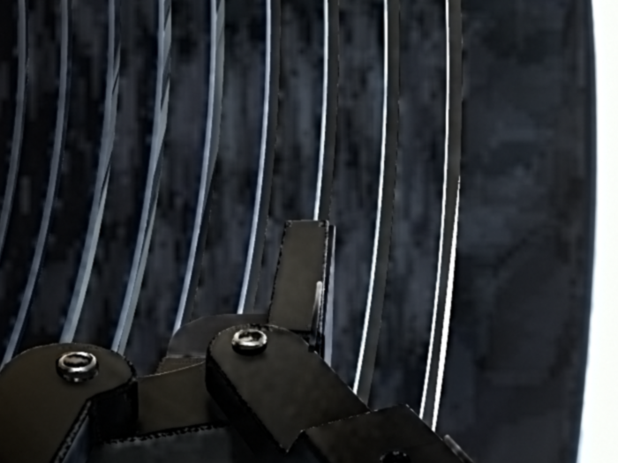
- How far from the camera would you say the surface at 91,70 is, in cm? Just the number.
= 49.0
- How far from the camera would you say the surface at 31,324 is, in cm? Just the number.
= 45.5
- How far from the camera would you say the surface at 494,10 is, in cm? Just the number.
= 44.9
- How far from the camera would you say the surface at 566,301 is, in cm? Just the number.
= 41.2
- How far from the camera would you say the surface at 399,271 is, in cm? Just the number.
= 42.7
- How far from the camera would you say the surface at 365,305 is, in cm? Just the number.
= 42.2
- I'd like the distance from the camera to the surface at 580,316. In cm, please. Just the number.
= 41.0
